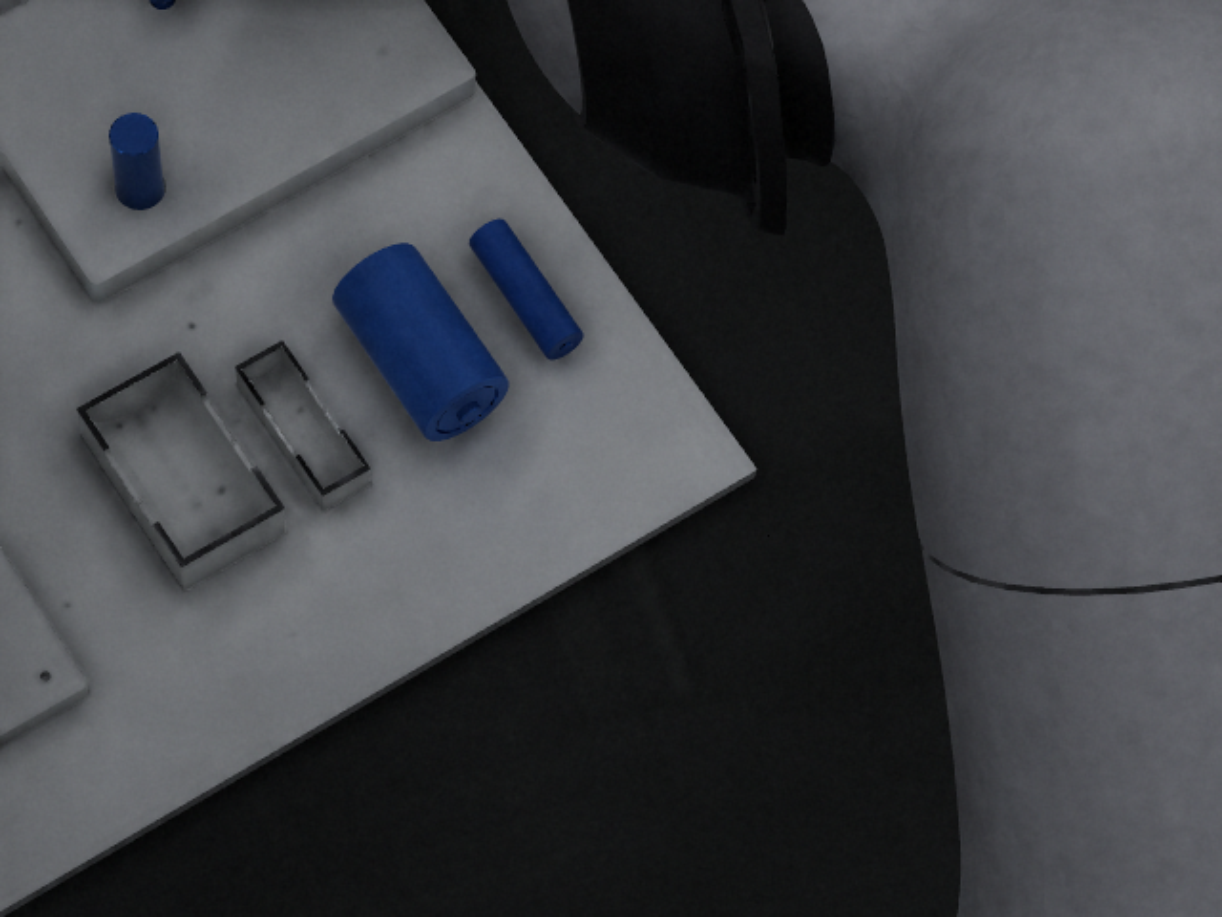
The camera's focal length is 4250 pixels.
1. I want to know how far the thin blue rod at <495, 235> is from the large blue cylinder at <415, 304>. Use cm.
5 centimeters
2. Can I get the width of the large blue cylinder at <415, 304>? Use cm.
3 centimeters
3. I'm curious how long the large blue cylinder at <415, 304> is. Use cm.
7 centimeters
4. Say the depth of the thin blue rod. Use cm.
141 centimeters
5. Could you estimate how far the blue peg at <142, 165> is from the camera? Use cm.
139 centimeters
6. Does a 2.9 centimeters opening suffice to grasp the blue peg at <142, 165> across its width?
yes
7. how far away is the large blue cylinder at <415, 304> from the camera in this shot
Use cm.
138 centimeters
